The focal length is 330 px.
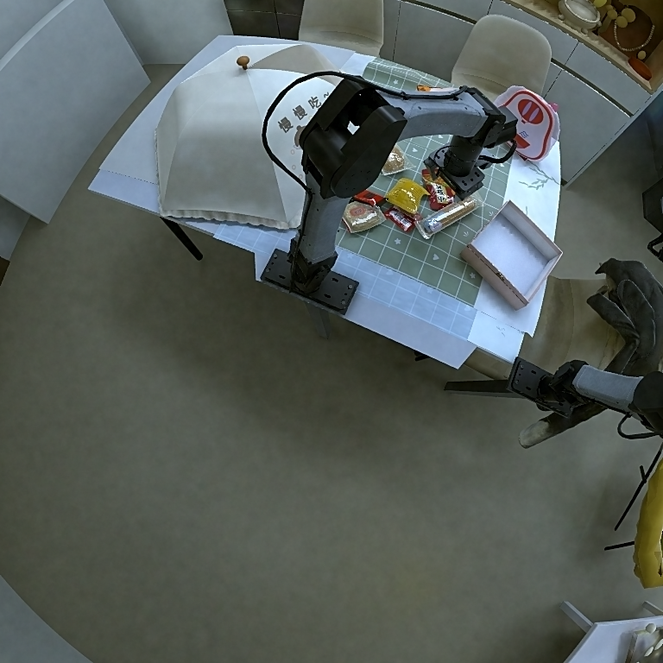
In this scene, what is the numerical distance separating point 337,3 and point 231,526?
8.625 feet

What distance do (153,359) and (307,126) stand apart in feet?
4.910

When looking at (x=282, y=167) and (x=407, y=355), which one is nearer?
(x=282, y=167)

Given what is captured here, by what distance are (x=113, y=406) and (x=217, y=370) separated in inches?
26.08

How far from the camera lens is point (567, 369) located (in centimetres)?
55.0

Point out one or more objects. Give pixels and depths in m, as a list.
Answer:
- pink cardboard box (526,266): 0.726 m
- long wrapped breadstick (458,209): 0.713 m
- yellow snack packet (409,196): 0.723 m
- round rice cracker packet (369,216): 0.730 m

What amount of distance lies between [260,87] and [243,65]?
0.277 ft

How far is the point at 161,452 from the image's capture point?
141.9 cm

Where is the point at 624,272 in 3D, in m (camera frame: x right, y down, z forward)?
(0.916, -0.185, 0.730)

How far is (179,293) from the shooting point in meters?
1.544

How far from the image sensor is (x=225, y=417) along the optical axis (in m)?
1.440

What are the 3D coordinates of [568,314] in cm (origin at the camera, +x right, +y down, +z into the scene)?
(85.7, -6.1, 97.7)

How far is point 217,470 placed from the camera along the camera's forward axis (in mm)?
1401

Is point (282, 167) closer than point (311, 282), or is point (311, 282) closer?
point (282, 167)

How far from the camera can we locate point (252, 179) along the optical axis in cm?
68.0

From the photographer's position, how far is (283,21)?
129.0 centimetres

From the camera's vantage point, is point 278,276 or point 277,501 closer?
point 278,276

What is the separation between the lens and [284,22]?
4.271ft
